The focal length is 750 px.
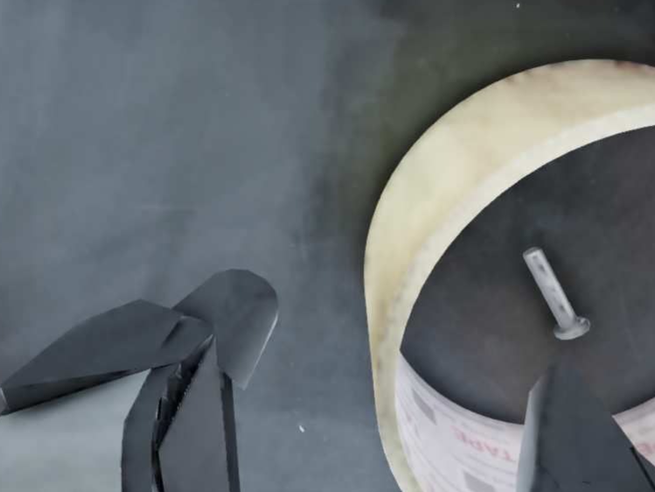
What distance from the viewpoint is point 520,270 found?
0.534 feet

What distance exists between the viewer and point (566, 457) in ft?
0.295

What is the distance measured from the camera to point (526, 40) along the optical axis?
0.147m

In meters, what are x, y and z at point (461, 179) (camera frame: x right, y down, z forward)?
(0.020, -0.010, 0.114)

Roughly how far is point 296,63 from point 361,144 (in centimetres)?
2.1

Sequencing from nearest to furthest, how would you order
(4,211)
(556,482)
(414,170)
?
(556,482) → (414,170) → (4,211)

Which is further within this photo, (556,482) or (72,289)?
(72,289)

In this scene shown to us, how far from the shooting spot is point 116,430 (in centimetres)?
6.6

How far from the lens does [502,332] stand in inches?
6.61

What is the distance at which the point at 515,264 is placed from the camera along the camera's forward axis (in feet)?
0.533

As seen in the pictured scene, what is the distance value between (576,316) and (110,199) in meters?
0.105

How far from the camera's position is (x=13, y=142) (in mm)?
155

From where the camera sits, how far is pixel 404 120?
0.152 metres

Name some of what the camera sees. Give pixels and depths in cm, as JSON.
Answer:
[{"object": "metal fastener", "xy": [567, 319], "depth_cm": 16.1}]

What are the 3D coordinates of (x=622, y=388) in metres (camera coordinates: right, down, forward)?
(0.068, 0.033, 0.172)

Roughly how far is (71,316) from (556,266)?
10.8 cm

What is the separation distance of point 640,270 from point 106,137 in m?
0.117

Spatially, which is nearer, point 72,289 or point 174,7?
point 174,7
